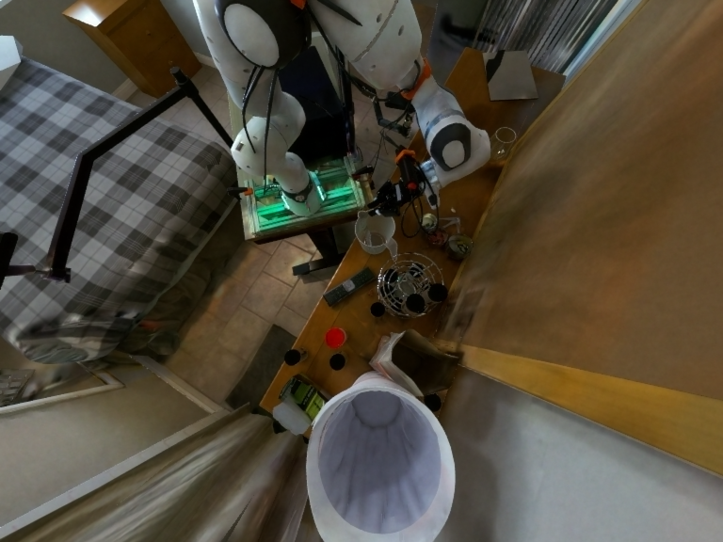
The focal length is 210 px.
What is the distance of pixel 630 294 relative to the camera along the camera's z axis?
0.21 m

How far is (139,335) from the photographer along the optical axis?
52.63 inches

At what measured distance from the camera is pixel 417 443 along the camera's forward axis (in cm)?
46.1

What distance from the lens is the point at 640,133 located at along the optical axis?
30.2cm

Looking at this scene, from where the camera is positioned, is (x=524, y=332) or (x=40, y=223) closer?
(x=524, y=332)

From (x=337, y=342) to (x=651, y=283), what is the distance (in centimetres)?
54.3

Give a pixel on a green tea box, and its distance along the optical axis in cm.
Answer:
(299, 423), 54.2 cm

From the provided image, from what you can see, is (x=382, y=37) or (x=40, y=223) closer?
(x=382, y=37)

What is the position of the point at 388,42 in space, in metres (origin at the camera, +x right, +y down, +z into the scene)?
(0.039, -0.333, 0.306)

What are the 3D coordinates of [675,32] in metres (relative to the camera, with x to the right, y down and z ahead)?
(0.502, -0.382, 0.335)

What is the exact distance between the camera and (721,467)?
12.5 cm

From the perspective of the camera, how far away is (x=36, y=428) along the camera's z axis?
844mm

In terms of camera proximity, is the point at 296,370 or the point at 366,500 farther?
the point at 296,370

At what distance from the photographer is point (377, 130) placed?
6.743 feet

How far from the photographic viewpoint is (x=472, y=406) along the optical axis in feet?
1.85

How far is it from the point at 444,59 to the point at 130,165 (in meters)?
2.04

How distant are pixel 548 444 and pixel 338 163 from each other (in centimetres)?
113.2

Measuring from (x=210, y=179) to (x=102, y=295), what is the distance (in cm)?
80.1

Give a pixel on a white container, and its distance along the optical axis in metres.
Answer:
[375, 476], 0.441 metres
